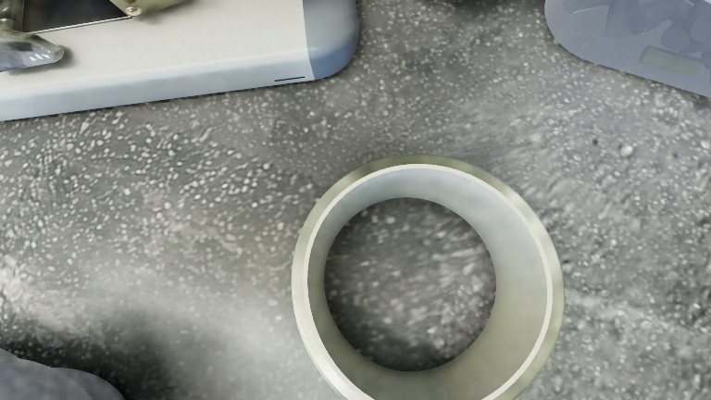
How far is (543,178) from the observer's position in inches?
6.73

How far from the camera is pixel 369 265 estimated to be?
16.7cm

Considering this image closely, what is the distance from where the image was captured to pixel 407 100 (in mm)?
183

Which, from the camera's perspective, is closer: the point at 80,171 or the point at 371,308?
the point at 371,308

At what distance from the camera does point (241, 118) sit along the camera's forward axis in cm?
18.6

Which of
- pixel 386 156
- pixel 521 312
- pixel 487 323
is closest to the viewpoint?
pixel 521 312

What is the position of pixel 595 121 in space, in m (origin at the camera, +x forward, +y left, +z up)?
(0.175, -0.110, 0.036)

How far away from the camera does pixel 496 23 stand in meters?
0.19

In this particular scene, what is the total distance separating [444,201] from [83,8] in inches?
7.29

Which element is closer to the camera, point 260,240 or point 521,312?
point 521,312

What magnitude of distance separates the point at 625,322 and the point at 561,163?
0.07m

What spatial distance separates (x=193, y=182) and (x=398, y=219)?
9.7 centimetres

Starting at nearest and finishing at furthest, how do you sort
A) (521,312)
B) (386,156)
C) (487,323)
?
(521,312) → (487,323) → (386,156)

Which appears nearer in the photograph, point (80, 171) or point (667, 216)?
point (667, 216)

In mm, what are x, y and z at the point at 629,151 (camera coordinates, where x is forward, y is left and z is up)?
(171, -123, 22)

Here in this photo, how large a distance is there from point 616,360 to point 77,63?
26.2 cm

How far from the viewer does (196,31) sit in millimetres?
171

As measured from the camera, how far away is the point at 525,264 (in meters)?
0.13

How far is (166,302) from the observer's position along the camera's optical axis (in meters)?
0.17

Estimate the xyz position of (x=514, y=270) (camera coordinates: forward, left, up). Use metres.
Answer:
(0.139, -0.058, -0.026)

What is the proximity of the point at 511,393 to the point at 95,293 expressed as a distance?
0.17 m

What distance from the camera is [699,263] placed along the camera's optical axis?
0.524 feet

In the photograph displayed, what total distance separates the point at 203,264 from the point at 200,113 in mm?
73
